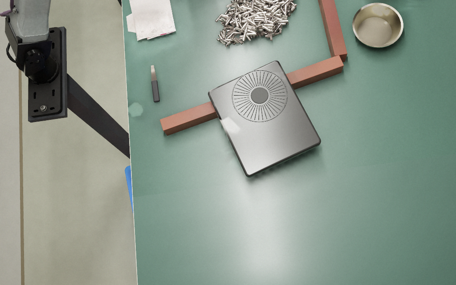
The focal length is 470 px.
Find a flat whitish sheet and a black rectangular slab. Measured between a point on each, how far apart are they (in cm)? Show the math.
Flat whitish sheet: pixel (144, 22), depth ≈ 102.5 cm
Black rectangular slab: pixel (267, 134), depth ≈ 87.5 cm
Gap across the image ≈ 35.7 cm
Depth gap = 102.5 - 87.5 = 15.0 cm
Straight-line distance = sqrt(gap across the image^2 + depth gap^2) = sqrt(35.7^2 + 15.0^2) = 38.7 cm
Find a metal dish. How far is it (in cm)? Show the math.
Position in the image: (370, 30)
Edge pixels: (352, 25), (403, 25)
Apparent span = 403 - 352 = 51 px
Actual span ≈ 10.0 cm
Distance = focal length * actual span / apparent span = 470 * 10.0 / 51 = 92.2 cm
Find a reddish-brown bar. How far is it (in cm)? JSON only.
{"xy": [172, 123], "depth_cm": 91.7}
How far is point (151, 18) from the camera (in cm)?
102.6
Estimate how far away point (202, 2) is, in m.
1.030
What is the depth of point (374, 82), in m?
0.939
